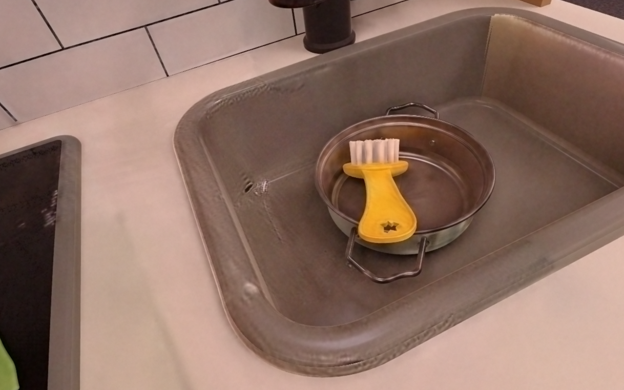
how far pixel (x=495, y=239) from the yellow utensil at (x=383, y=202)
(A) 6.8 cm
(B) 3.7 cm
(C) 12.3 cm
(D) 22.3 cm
A

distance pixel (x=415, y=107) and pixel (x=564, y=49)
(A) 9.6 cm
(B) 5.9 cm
A

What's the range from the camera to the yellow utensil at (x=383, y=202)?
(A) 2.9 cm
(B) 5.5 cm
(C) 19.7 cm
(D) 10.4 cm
C

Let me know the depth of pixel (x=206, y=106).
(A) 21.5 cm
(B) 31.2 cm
A

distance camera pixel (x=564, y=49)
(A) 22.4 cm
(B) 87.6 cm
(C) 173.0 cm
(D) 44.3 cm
A

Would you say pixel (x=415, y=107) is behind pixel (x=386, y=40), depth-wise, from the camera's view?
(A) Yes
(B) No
A

